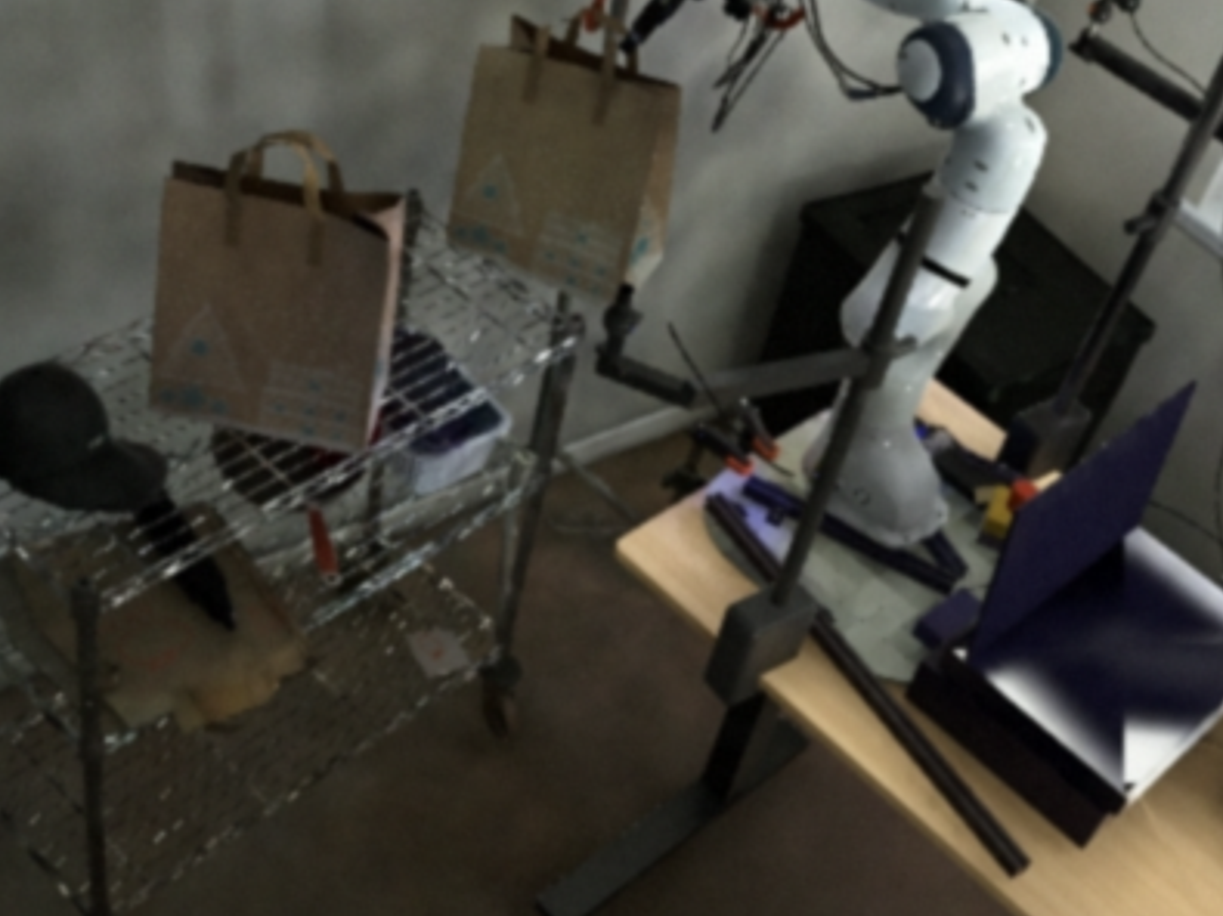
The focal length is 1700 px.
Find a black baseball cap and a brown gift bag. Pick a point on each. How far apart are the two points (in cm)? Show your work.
Black baseball cap: pixel (47, 419), depth ~ 211.4 cm
Brown gift bag: pixel (599, 131), depth ~ 250.9 cm
Offset in the image plane ~ 81.8 cm
Depth offset = 250.9 - 211.4 = 39.5 cm
Distance = sqrt(offset in the image plane**2 + depth offset**2) = sqrt(81.8**2 + 39.5**2) = 90.8 cm
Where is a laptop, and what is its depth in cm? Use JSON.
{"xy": [1079, 651], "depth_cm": 219.7}
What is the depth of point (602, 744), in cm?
333.9
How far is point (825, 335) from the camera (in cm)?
357.3
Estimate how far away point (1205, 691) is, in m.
2.189
